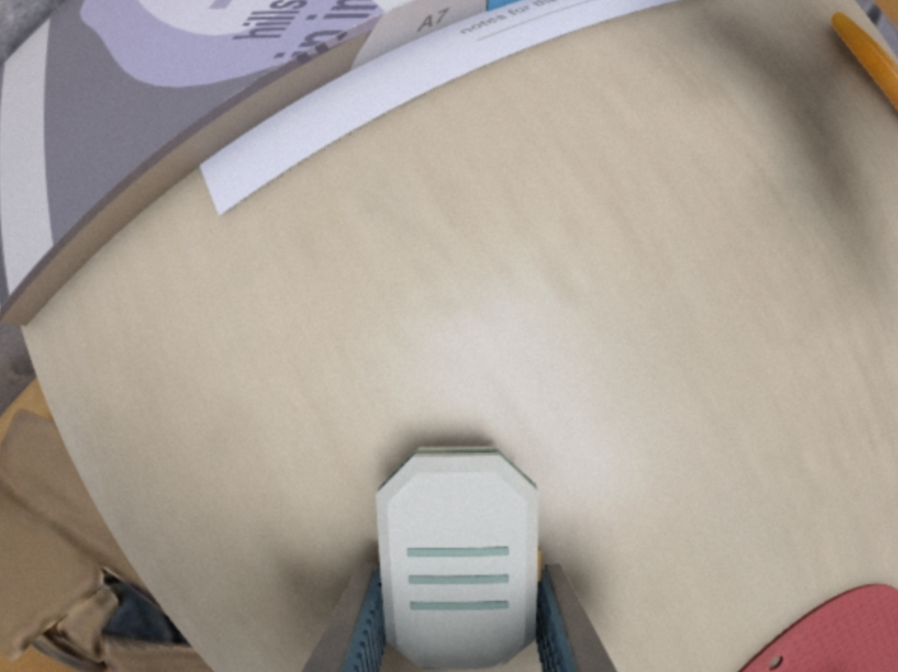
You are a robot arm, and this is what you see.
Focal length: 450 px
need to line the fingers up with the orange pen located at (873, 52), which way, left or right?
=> With the gripper as reference, the orange pen located at (873, 52) sits to the right.
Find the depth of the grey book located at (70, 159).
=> The grey book located at (70, 159) sits 5.2 inches from the camera.
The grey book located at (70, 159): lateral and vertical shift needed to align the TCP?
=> The end effector points straight at the grey book located at (70, 159) after shifting 6.6 inches to the left and 6.1 inches up.
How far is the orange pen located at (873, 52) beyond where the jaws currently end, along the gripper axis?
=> Counting only the direction the gripper points, the orange pen located at (873, 52) is ahead of the jaw tips by 1.7 inches.
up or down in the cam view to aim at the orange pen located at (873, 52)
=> To point straight at the orange pen located at (873, 52), the robot's hand shifts in its camera picture up.
